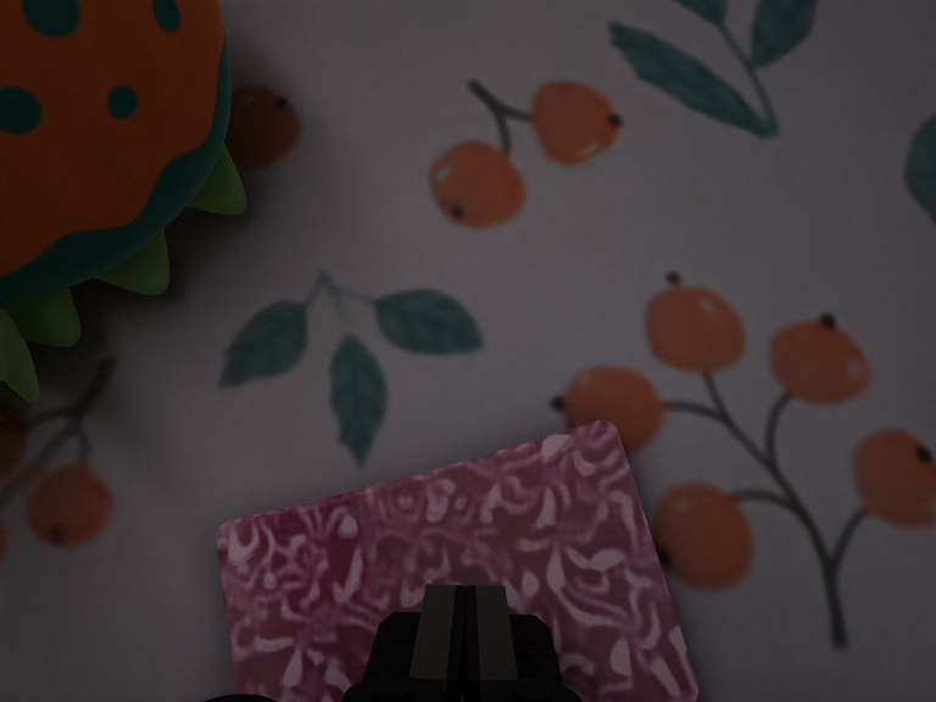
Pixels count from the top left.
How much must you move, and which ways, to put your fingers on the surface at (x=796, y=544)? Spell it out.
right: seven centimetres, up: one centimetre, forward: three centimetres
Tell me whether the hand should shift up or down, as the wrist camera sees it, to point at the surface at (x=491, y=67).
up
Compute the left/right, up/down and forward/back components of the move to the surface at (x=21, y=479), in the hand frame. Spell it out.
left: ten centimetres, up: two centimetres, forward: five centimetres
